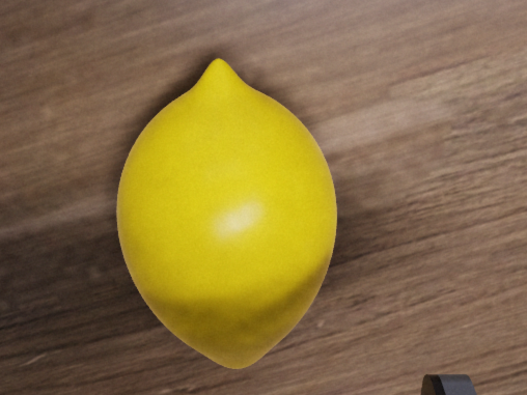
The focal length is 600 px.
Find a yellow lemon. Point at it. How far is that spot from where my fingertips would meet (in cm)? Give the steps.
Where the fingertips would meet: at (185, 384), depth: about 11.3 cm
Yellow lemon: at (183, 197), depth: about 13.6 cm
Ahead = object depth - fingertip depth = 13.6 - 11.3 = 2.3 cm
Right of the fingertips: about -0.4 cm
Down from the fingertips: about -3.5 cm
Straight-line distance = sqrt(ahead^2 + right^2 + down^2) = sqrt(2.3^2 + (-0.4)^2 + (-3.5)^2) = 4.2 cm
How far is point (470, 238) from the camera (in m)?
0.205
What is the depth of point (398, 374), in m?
0.233
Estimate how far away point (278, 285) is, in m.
0.144
